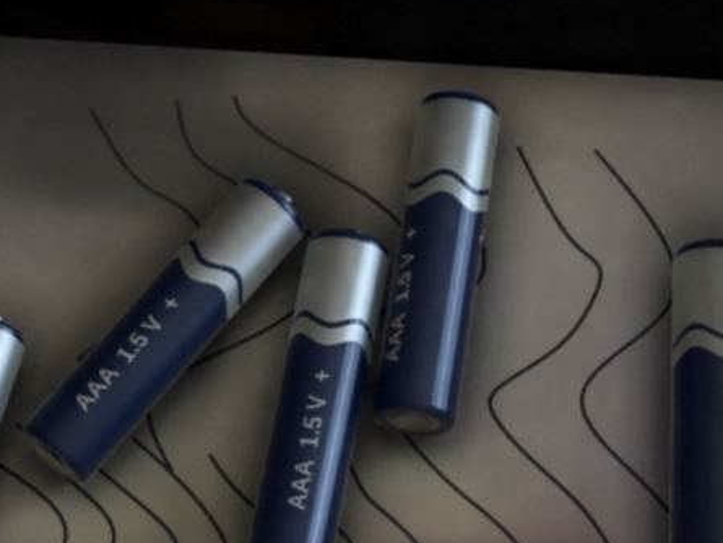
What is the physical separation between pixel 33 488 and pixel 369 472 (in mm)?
41

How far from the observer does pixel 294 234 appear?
42.1 centimetres

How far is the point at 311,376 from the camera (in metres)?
0.409

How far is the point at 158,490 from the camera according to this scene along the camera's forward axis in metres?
0.415

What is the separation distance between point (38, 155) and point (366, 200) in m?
0.043

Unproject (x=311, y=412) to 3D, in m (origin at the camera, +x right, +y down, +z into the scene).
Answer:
(-0.006, 0.017, 0.407)

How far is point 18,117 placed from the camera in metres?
0.436

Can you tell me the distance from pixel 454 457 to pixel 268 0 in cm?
6.4

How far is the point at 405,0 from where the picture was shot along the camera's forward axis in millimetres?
429

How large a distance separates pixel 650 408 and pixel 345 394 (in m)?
0.038

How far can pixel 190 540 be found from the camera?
1.353 feet

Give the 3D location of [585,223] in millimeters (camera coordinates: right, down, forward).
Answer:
(28, -6, 426)

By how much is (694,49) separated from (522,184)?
0.092 ft

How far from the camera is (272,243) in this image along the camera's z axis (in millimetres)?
418

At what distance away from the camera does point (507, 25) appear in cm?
43.0

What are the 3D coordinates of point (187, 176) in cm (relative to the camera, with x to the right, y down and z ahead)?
(-2.2, -1.2, 43.2)

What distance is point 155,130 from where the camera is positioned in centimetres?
43.5

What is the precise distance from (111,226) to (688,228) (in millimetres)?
73
